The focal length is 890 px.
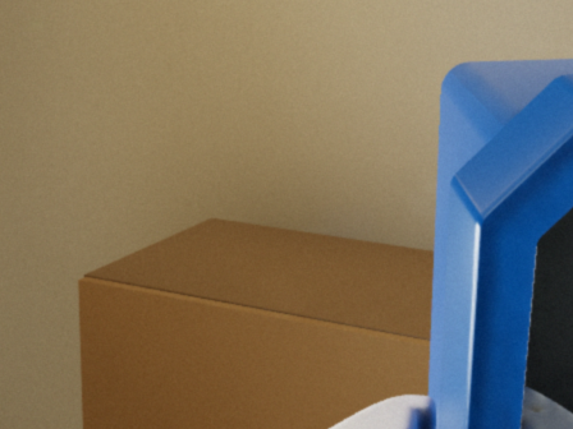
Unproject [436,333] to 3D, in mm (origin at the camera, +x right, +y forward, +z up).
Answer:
(23, 134, -18)

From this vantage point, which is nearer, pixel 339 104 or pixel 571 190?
pixel 571 190

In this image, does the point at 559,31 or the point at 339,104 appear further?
the point at 339,104

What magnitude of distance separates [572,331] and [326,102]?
1679mm

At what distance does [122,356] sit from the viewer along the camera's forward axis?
155.8 centimetres

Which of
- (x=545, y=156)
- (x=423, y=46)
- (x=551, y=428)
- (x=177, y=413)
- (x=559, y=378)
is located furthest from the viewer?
(x=423, y=46)

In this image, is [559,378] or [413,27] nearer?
[559,378]

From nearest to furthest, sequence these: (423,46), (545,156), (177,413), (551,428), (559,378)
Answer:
(545,156), (551,428), (559,378), (177,413), (423,46)

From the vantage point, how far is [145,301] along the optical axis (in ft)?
4.954

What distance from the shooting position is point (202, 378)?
1494mm

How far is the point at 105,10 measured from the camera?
198.2 cm

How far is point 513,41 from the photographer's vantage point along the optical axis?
1.610 m

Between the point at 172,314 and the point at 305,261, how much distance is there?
0.971 feet

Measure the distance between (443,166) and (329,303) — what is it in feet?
4.412

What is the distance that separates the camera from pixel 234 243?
177.4 cm

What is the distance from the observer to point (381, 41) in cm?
172.1

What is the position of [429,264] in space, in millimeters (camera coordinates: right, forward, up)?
(268, 1661, -95)

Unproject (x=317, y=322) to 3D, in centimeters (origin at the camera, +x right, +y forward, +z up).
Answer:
(4.9, 138.6, -16.7)

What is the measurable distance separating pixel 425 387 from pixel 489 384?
127.8cm

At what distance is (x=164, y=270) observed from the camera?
1.609m

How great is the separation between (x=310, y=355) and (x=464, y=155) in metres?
1.309

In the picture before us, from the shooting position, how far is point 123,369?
61.53 inches

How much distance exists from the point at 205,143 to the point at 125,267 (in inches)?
16.78
